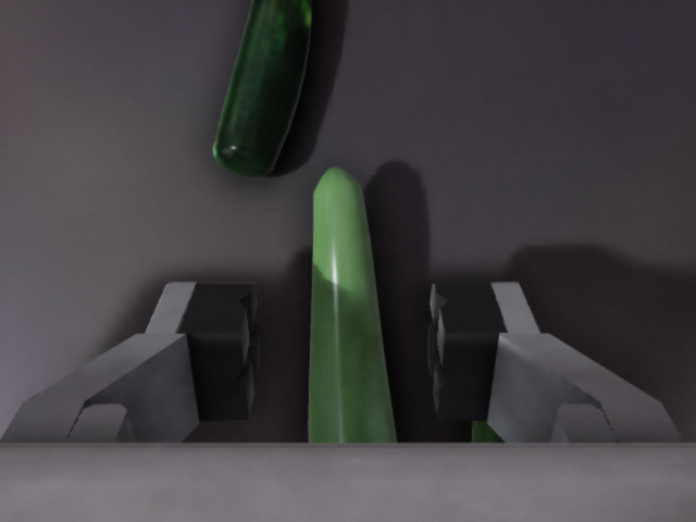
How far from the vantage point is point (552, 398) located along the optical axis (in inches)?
3.71

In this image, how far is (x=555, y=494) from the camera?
0.208 ft

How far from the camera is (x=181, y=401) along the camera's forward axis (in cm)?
10.4

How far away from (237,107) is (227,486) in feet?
0.284

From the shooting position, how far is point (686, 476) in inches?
2.57

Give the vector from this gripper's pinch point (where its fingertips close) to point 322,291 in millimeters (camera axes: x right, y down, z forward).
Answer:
(-4, -3, 4)

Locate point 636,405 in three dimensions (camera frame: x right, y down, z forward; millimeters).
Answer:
(37, 18, 86)

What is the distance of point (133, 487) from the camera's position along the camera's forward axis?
0.209ft

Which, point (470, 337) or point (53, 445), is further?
point (470, 337)

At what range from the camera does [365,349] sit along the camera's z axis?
0.414 ft

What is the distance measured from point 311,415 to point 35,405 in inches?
2.27

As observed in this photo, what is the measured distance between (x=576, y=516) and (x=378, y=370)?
6.9cm

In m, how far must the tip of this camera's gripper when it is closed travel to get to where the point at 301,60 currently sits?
0.053

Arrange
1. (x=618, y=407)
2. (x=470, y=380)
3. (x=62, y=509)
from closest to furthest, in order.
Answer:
(x=62, y=509) → (x=618, y=407) → (x=470, y=380)

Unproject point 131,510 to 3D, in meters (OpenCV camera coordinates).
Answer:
(-0.020, 0.023, 0.062)

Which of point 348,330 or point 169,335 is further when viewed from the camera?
point 348,330

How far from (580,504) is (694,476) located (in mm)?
12

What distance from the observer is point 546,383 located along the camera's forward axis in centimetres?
9.4

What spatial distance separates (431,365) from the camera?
119 mm

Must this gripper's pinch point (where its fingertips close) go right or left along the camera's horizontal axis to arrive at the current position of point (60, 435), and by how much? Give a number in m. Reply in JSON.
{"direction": "left", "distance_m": 0.034}

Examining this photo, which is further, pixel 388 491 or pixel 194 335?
pixel 194 335

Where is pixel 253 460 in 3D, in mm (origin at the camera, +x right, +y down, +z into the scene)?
(-9, 20, 68)

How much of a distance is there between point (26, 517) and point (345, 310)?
0.232 feet

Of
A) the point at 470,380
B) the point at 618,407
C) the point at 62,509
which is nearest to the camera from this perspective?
the point at 62,509

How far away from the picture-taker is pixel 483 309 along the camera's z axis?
0.107 m

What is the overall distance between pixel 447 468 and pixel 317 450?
13mm
